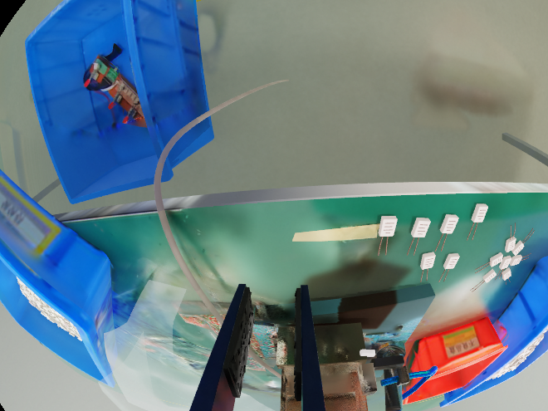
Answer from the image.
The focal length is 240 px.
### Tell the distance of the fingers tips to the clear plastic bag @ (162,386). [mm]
218

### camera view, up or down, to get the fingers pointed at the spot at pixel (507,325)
down

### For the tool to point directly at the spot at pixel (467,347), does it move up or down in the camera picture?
down

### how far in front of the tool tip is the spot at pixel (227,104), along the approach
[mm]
187

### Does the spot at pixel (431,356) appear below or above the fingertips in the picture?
below

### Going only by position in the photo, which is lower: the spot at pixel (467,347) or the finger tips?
the spot at pixel (467,347)

